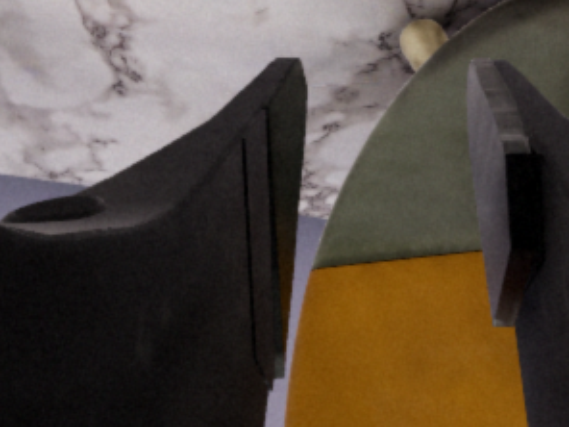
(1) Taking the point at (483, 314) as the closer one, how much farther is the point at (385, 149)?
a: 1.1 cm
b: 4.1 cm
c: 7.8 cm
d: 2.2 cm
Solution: b: 4.1 cm
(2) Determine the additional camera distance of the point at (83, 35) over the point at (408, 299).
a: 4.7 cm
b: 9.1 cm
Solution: b: 9.1 cm
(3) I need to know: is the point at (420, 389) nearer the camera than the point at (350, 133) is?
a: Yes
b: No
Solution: a: Yes
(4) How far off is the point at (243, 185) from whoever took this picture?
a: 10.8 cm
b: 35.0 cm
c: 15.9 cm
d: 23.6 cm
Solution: a: 10.8 cm
